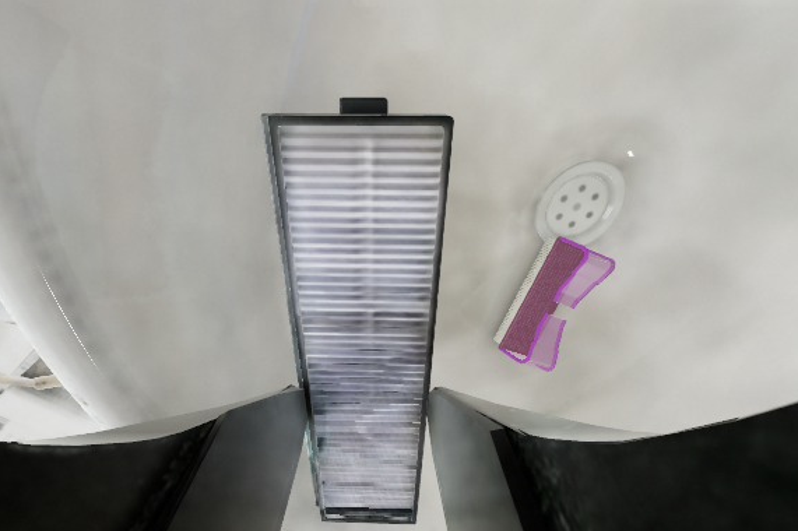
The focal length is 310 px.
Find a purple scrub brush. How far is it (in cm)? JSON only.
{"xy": [540, 351], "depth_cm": 18.4}
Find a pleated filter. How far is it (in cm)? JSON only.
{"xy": [376, 343], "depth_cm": 9.4}
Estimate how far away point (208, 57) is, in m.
0.085
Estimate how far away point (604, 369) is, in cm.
22.9
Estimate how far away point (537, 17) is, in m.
0.128
